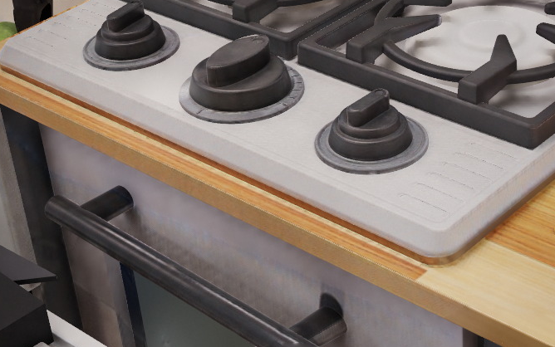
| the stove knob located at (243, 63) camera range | 56.3 cm |
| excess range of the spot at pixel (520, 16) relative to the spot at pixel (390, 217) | 12.0 cm |
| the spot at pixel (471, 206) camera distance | 48.9 cm |
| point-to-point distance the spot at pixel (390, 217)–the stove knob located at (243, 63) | 11.6 cm |
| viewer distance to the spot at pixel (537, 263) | 47.6 cm |
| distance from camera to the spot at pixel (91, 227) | 62.0 cm |
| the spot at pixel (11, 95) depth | 62.8 cm |
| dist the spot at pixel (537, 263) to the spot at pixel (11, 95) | 29.0 cm |
